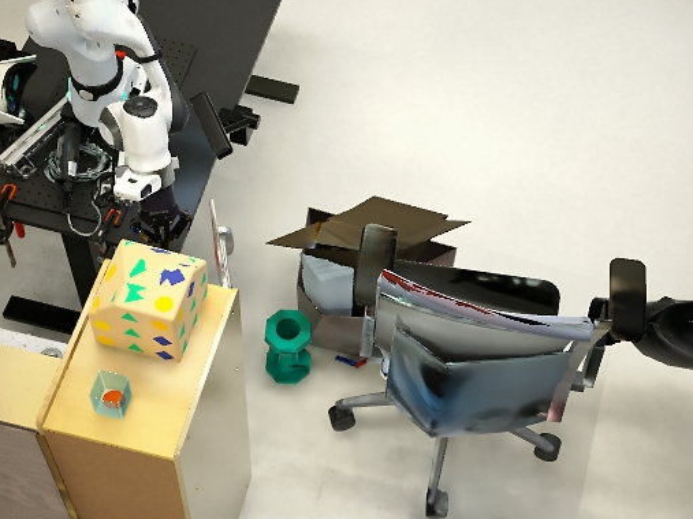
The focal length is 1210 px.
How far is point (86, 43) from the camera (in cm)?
278.2
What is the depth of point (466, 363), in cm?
280.2
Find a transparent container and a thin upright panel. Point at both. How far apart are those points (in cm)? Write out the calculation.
Transparent container: pixel (103, 384), depth ≈ 232.4 cm
Thin upright panel: pixel (222, 254), depth ≈ 255.2 cm
Offset in the image plane ≈ 31.0 cm
Depth offset = 255.2 − 232.4 = 22.8 cm
Straight-line distance = √(offset in the image plane² + depth offset²) = √(31.0² + 22.8²) = 38.5 cm
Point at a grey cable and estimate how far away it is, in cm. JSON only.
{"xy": [101, 159], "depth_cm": 297.2}
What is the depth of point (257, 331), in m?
3.577
